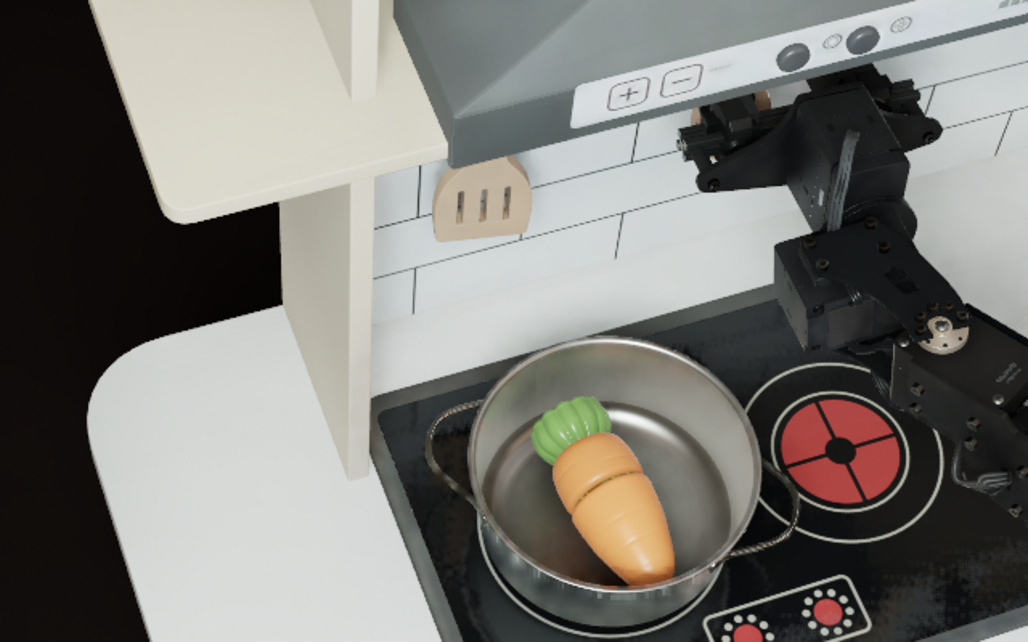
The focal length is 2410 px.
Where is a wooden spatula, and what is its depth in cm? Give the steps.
Location: (461, 230)
Edges: (432, 203), (531, 193)
Span in the image = sqrt((531 - 432)^2 + (203 - 193)^2) = 100 px
True span ≈ 4.1 cm
Distance = focal length * true span / span in the image = 2410 * 4.1 / 100 = 98.8 cm
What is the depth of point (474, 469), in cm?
97.8
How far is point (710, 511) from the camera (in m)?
1.031
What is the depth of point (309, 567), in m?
1.011
